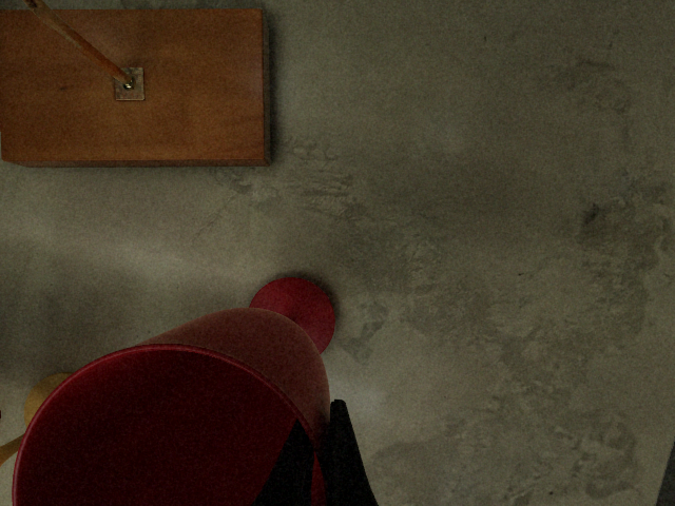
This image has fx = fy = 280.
The camera sees the wine glass rack at (153, 76) at a depth of 9 in.
From the viewpoint of this photo, the spot at pixel (495, 170) is 10 in away.
Out of the spot at pixel (229, 408) and the spot at pixel (547, 456), closest to the camera is the spot at pixel (229, 408).
Between the spot at pixel (475, 52) and the spot at pixel (116, 488), the object deeper in the scene is the spot at pixel (475, 52).
The distance between the lens and the spot at pixel (513, 215) is 10 in.
Measured from the camera, the spot at pixel (74, 159) is 9 in away.
